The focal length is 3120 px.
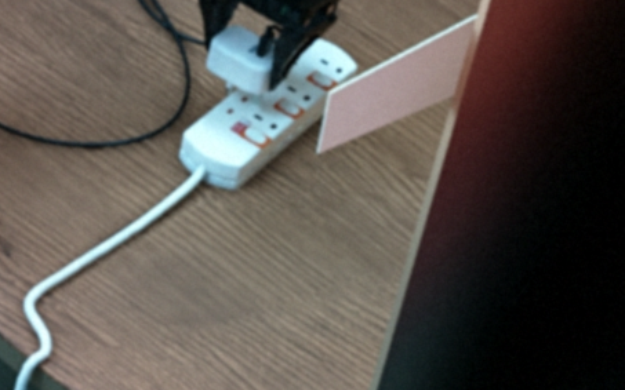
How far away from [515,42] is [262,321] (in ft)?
1.965

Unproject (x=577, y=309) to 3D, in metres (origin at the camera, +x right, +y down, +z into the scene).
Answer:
(0.203, 0.088, 2.388)

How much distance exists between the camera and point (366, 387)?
98.85 inches

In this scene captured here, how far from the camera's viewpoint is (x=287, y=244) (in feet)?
8.595

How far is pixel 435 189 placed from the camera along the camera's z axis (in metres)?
2.047

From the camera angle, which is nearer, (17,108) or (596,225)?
(596,225)

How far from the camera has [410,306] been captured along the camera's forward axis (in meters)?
2.131

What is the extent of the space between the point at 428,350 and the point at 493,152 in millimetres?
187

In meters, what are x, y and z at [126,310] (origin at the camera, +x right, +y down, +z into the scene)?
(-0.151, 0.094, 2.524)

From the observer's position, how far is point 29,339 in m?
2.479

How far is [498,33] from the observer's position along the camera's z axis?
1.981 m

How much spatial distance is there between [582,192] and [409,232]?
42.3 centimetres

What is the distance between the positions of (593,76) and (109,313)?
54.8 centimetres

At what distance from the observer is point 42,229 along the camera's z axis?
2577mm

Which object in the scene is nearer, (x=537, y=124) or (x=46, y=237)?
(x=537, y=124)

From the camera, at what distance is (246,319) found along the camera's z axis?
2.544 meters

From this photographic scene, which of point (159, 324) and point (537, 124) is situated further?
point (159, 324)

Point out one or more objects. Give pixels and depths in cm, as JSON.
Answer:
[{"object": "white charger plug", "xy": [231, 58], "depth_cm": 264.6}, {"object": "black charging cable", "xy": [167, 26], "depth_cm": 279.7}]
